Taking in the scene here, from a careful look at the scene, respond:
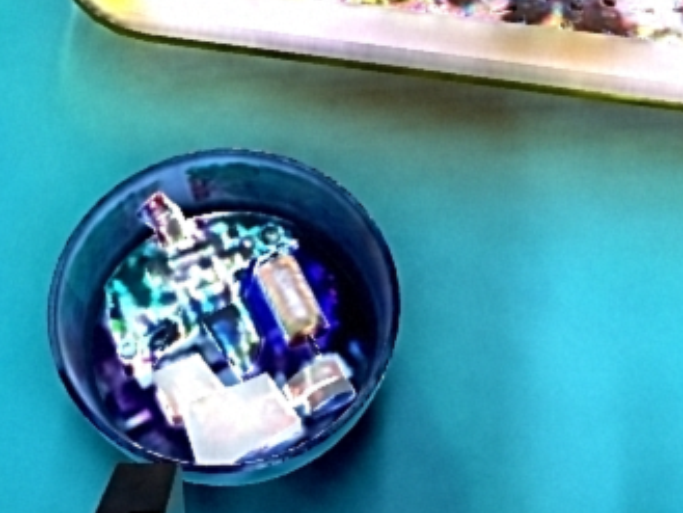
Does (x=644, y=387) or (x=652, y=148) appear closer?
(x=644, y=387)

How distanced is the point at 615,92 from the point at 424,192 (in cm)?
4.5

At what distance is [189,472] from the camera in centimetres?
23.4

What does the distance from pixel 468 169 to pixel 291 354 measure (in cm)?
6.1

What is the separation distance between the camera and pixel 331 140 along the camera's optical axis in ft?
0.976

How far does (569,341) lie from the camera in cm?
27.8

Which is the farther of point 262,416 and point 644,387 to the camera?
point 644,387

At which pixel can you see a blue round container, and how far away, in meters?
(175, 295), 0.265 meters

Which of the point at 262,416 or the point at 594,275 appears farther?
the point at 594,275

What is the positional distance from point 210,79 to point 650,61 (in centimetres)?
9.5

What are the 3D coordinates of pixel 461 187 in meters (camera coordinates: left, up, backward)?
(-0.025, 0.014, -0.293)

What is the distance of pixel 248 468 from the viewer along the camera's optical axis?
0.233 meters

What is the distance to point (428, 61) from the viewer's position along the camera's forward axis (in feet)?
0.900

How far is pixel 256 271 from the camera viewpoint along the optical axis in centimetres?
26.9

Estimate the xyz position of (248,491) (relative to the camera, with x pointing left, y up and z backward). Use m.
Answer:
(0.018, -0.044, -0.265)

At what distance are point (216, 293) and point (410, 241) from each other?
0.045 m

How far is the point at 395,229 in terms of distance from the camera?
0.288 m

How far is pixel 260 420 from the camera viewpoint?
24.8 centimetres
